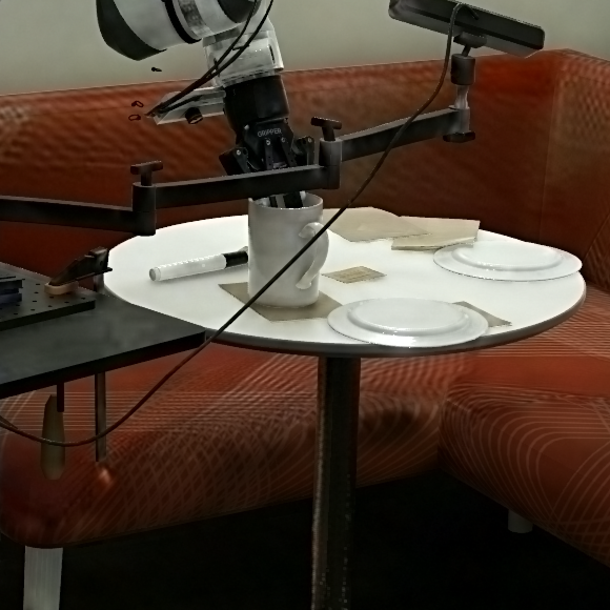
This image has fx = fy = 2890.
measured distance the large white plate at pixel (556, 263) to the brown rectangular sheet at pixel (281, 317) = 0.43 meters.
measured distance the surface at (227, 269) to the surface at (19, 43) = 0.90 meters.
measured distance the surface at (122, 568) to the surface at (348, 312) = 1.27 meters.
measured distance the surface at (88, 286) to the surface at (63, 211) = 1.35 meters.
the surface at (63, 211) depth value = 2.91 meters.
